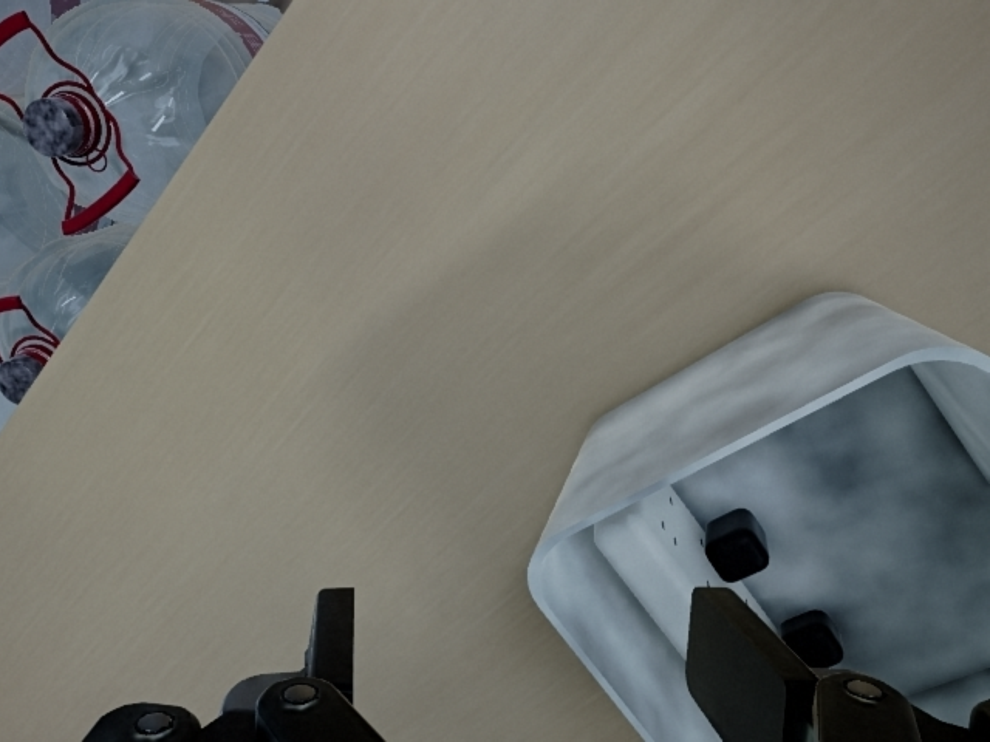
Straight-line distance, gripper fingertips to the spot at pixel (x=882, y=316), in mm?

306 mm.

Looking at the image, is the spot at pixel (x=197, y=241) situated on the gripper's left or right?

Left.

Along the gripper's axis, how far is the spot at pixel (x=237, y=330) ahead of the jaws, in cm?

41.1 cm.

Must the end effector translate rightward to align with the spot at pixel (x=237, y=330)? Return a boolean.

False

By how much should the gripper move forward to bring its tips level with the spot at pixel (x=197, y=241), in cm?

40.4 cm.

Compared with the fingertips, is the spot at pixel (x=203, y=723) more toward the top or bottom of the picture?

Bottom.

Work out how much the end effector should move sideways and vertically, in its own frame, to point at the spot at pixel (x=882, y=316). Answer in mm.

Right: 209 mm / up: 42 mm.

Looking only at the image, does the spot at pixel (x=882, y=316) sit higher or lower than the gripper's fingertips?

Higher.

